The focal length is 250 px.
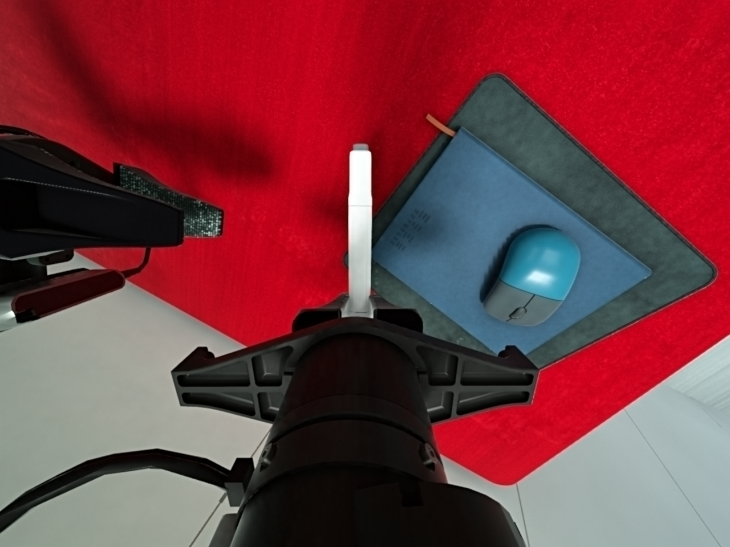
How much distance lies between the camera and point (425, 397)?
0.377 ft

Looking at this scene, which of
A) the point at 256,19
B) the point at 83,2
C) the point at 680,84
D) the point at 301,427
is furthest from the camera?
the point at 83,2

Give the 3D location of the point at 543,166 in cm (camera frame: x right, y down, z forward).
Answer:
(16.4, -9.9, 23.1)

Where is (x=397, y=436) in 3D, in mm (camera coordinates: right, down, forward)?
(8, 41, 64)

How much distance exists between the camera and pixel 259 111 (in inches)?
11.59

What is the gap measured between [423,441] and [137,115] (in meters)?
0.509

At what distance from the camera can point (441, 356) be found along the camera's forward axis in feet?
0.375

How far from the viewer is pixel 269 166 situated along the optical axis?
0.317 meters

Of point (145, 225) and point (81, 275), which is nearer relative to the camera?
point (145, 225)

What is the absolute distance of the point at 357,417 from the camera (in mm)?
68

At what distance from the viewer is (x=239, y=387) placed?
11.3 cm

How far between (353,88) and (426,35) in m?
0.078

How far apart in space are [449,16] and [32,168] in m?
0.298

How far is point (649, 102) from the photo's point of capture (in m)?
0.198

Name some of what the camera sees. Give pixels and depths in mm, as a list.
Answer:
- white pen (359, 282): 181 mm

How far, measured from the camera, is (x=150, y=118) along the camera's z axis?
1.127ft

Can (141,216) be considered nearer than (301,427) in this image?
No

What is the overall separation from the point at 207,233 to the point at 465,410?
0.663 feet
